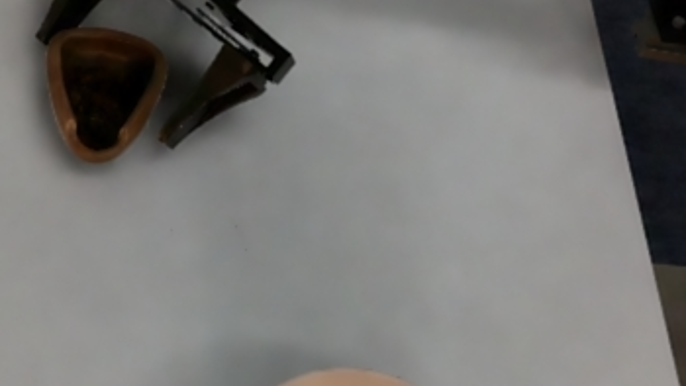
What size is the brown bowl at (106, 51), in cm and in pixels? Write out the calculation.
True size ≈ 6.8 cm
Edges: (49, 96), (160, 96)
Size in the image = 160 − 49 = 111 px
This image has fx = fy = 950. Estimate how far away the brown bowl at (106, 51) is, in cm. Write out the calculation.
Distance = focal length × true size / size in the image = 950 × 6.8 / 111 = 58.2 cm
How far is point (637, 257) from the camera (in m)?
0.67
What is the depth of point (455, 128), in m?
0.68
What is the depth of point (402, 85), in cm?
68.9
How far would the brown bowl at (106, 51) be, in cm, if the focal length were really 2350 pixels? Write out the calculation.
Distance = focal length × true size / size in the image = 2350 × 6.8 / 111 = 144.0 cm
